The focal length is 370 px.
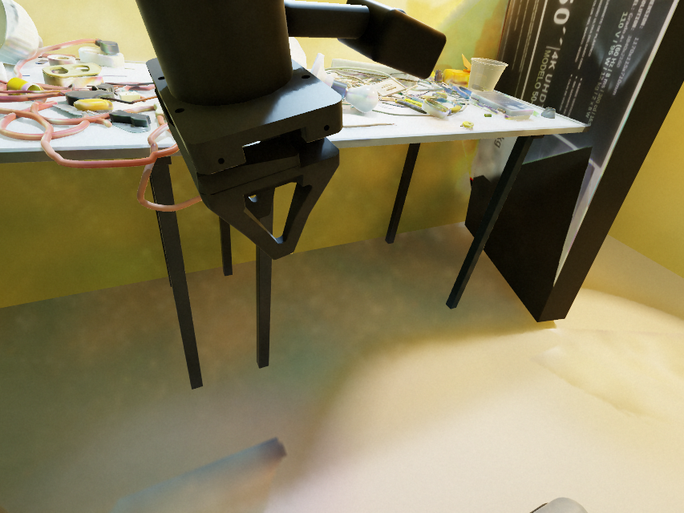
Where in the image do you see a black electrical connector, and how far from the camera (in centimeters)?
(118, 118), 60.5 centimeters

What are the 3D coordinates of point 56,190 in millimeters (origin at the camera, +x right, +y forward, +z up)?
(-836, 1053, 194)

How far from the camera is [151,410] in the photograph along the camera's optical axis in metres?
0.986

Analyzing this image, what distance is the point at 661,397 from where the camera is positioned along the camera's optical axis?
1280 millimetres

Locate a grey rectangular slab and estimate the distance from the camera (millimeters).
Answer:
(514, 111), 977 millimeters

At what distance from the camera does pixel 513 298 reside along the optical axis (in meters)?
1.590

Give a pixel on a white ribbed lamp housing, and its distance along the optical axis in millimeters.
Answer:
[7,27], 701 millimeters

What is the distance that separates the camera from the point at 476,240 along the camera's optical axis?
1.297 meters

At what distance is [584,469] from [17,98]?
1.535 m

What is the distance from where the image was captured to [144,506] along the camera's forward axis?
0.816 metres

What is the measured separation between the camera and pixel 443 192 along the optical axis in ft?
6.061

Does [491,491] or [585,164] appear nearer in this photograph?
[491,491]

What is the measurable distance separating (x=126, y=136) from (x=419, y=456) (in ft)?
3.301

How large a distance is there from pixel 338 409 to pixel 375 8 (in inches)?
41.63

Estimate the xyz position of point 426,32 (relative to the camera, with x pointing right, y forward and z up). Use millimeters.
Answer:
(41, 181, 109)

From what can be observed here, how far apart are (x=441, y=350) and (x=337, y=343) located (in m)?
0.365

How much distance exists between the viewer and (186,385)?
105.8 centimetres

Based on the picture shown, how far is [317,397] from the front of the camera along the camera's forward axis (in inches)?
42.97

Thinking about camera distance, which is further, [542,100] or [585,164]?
[542,100]

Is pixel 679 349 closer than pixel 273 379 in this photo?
No
